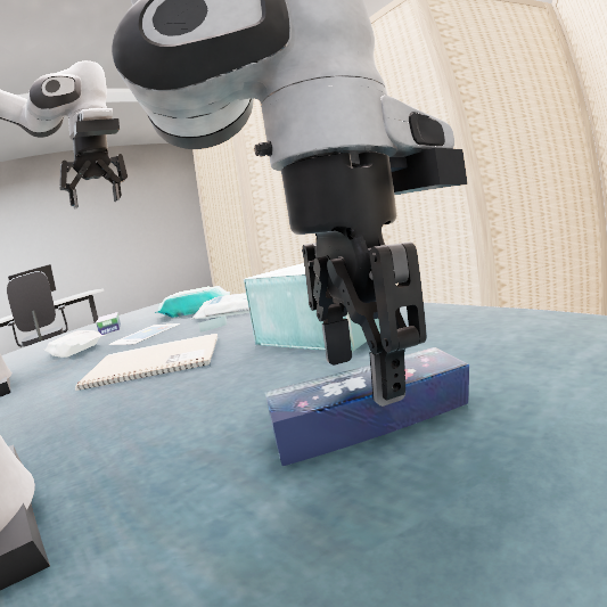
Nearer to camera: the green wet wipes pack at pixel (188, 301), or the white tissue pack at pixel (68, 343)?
The white tissue pack
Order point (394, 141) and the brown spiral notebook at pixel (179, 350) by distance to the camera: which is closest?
Point (394, 141)
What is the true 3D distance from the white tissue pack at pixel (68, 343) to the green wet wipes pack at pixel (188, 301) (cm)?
31.9 cm
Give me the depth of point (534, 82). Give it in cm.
90.9 cm
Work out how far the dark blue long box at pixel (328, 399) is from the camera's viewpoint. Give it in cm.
25.2 cm
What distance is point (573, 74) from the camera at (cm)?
87.6 cm
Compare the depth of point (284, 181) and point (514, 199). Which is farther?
Point (514, 199)
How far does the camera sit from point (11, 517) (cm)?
15.4 cm
